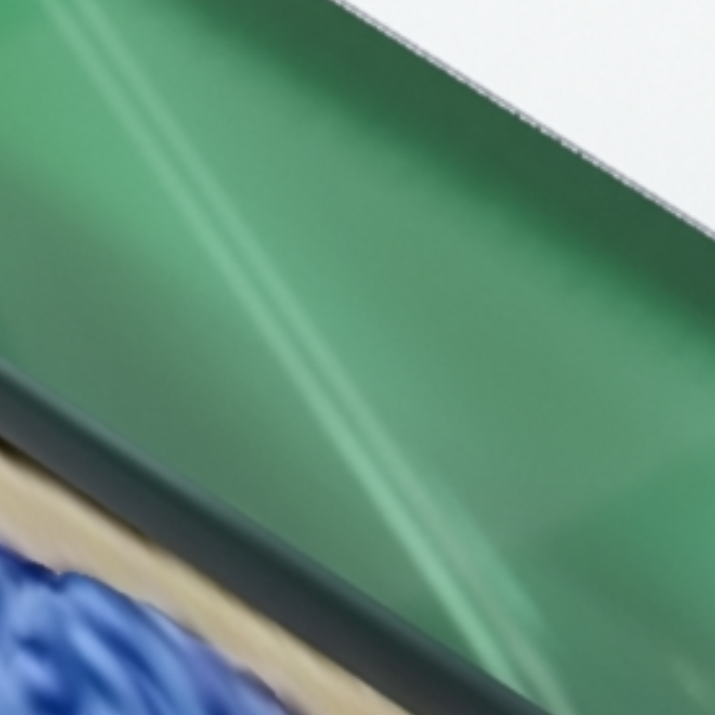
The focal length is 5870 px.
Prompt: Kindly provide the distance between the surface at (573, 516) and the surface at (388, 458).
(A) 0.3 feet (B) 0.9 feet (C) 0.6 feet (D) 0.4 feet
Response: (A) 0.3 feet

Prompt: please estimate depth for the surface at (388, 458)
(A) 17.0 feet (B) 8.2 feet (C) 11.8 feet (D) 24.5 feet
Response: (B) 8.2 feet

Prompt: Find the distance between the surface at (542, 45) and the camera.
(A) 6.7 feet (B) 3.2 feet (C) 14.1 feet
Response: (A) 6.7 feet

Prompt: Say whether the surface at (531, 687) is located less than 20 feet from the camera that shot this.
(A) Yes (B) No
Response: (A) Yes

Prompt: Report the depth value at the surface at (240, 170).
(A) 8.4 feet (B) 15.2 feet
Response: (A) 8.4 feet

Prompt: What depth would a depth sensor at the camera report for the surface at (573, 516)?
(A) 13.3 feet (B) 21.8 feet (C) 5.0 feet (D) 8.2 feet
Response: (D) 8.2 feet

